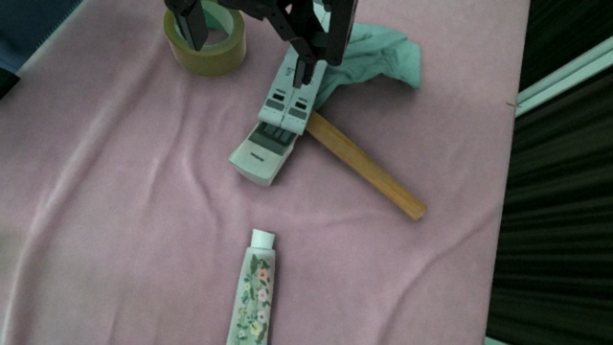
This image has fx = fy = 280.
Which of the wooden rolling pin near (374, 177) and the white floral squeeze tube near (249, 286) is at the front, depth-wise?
The white floral squeeze tube

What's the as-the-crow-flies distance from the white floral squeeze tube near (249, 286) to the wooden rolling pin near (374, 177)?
21 centimeters

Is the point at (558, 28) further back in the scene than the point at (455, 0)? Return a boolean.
True

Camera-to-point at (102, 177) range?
35 centimeters

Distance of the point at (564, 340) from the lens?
66 centimeters

